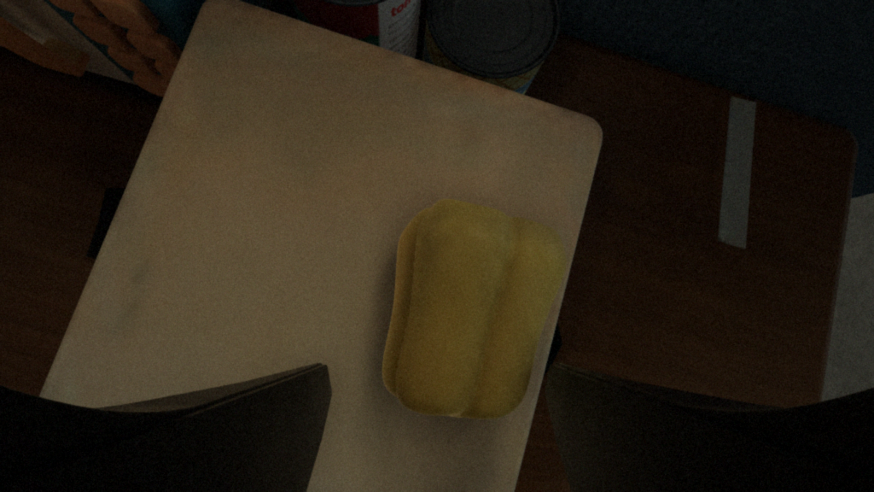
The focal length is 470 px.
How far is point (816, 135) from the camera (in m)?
0.290
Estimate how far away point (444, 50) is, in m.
0.219
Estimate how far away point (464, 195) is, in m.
0.161
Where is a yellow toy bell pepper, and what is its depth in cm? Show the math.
Location: (480, 268)
Endpoints: (442, 415), (493, 208)
Size in pixels = √((493 - 442)² + (415 - 208)²) = 213 px
Actual size ≈ 5.2 cm
Depth = focal length · actual size / size in pixels = 470 · 5.2 / 213 = 11.5 cm
